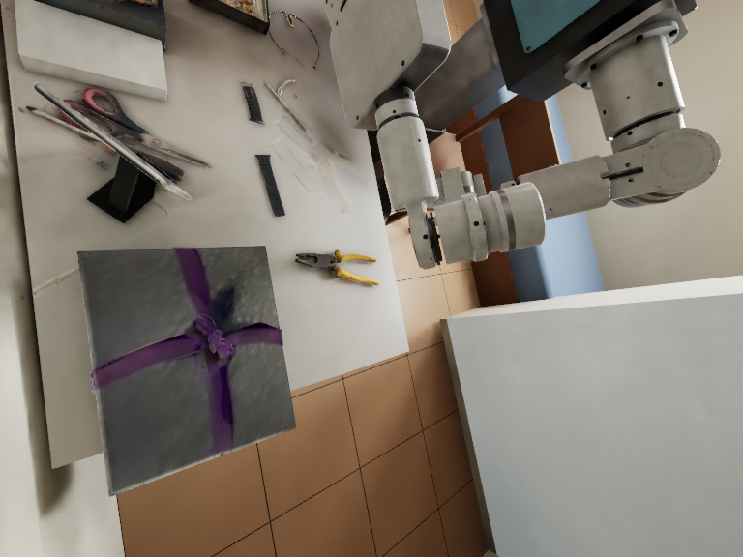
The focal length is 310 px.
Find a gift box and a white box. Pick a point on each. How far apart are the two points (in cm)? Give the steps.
Gift box: at (165, 322), depth ~ 43.1 cm
White box: at (79, 51), depth ~ 47.4 cm
Gap in the image plane ~ 43.3 cm
Depth gap = 47.4 - 43.1 = 4.3 cm
Straight-line distance = sqrt(gap in the image plane**2 + depth gap**2) = sqrt(43.3**2 + 4.3**2) = 43.5 cm
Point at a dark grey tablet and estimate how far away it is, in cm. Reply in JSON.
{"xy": [136, 163], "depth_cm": 33.5}
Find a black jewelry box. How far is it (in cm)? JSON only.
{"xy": [254, 22], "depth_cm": 67.1}
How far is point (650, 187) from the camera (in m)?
0.53
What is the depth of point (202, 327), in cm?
44.8
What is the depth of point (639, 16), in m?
0.51
